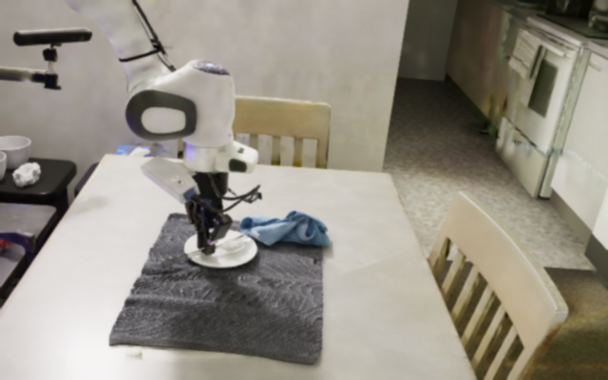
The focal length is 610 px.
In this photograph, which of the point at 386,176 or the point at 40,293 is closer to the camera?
the point at 40,293

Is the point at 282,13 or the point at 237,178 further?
the point at 282,13

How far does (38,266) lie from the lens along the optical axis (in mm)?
1089

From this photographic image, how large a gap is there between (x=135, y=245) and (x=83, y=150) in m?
1.416

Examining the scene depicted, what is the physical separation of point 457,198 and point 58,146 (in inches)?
70.00

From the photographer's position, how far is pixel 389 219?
4.533 feet

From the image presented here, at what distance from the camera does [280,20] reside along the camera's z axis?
224.9 centimetres

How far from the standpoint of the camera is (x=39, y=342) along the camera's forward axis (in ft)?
2.990

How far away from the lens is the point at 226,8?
7.306ft

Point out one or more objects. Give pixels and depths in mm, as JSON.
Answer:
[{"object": "wooden chair", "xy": [292, 112], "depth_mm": 1669}, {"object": "blue cloth", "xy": [302, 232], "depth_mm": 1212}, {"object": "crumpled tissue", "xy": [27, 178], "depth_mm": 2103}]

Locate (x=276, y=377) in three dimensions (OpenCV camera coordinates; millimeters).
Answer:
(-40, 275, 890)

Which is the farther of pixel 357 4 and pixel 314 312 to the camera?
pixel 357 4

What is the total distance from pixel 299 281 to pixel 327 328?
0.435 feet

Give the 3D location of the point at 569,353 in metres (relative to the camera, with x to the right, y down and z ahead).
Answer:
(0.963, 0.594, 2.203)

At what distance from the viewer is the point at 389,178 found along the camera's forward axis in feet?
5.247

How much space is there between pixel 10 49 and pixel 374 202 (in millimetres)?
1611

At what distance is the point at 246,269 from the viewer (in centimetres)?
113.8

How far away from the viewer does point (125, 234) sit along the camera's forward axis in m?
1.218
